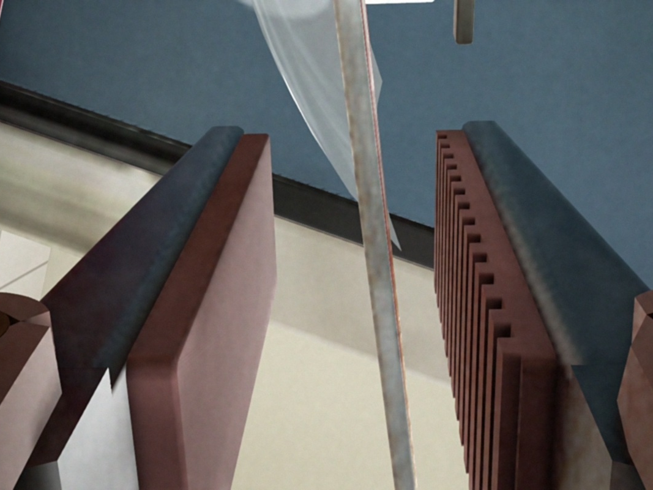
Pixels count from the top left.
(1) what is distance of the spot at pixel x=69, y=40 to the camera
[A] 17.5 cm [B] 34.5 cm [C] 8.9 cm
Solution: [B] 34.5 cm
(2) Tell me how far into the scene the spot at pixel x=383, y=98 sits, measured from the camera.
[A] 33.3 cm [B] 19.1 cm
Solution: [A] 33.3 cm
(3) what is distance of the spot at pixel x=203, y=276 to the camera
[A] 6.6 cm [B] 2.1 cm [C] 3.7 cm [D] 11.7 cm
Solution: [A] 6.6 cm
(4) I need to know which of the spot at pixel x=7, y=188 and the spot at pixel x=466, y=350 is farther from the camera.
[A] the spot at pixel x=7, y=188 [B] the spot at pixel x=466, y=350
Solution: [A] the spot at pixel x=7, y=188
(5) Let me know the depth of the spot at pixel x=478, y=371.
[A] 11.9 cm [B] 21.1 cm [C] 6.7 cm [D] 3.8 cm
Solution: [C] 6.7 cm
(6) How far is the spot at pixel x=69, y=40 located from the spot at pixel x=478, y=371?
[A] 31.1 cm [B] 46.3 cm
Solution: [A] 31.1 cm
